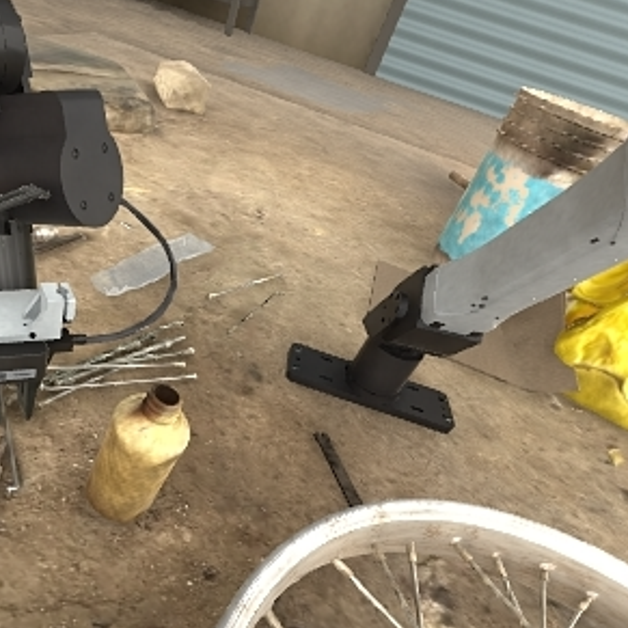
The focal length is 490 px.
What's the distance to the small bottle at pixel (154,432) from the camera position (centimetres)?

The depth is 28.9 cm.

Point (590,566) closer than point (480,171)? Reply YES or NO.

YES

Point (361,264) and point (70,190): which one is nearer to the camera?

The closer one is point (70,190).

